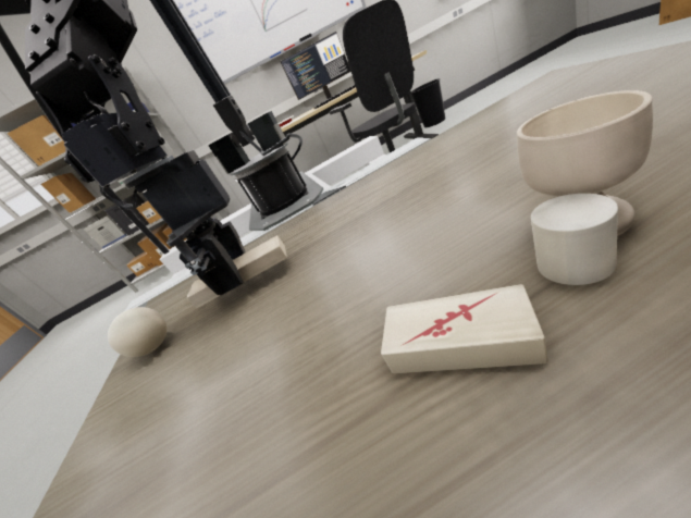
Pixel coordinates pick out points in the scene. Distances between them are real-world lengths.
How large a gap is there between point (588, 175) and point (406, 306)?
95mm

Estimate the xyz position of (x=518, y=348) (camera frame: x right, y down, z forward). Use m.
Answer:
(0.063, 0.033, 0.108)

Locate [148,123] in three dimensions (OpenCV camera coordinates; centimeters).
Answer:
(-13.4, -9.1, 19.5)

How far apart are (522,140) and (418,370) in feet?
0.381

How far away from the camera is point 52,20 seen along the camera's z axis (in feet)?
0.576

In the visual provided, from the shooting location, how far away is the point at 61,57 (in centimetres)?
16.9

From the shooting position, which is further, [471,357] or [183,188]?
[183,188]

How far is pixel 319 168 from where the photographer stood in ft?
1.996

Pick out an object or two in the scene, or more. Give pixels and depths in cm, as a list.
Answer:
- small off-white cylinder (583, 223): 11.6 cm
- cream ball (135, 322): 23.2 cm
- light wooden block (262, 262): 25.2 cm
- wooden goblet (611, 149): 11.7 cm

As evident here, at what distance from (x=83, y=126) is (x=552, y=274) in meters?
0.264

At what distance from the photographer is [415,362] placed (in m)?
0.125

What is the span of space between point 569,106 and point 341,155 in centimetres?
50.7

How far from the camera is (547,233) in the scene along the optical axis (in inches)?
4.86

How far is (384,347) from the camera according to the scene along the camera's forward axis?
0.128 m

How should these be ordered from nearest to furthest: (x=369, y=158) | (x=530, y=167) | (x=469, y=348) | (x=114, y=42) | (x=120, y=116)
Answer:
1. (x=469, y=348)
2. (x=530, y=167)
3. (x=120, y=116)
4. (x=114, y=42)
5. (x=369, y=158)

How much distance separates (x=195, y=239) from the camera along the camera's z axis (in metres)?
0.216

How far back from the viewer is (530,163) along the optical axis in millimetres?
138

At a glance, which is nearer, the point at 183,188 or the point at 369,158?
the point at 183,188
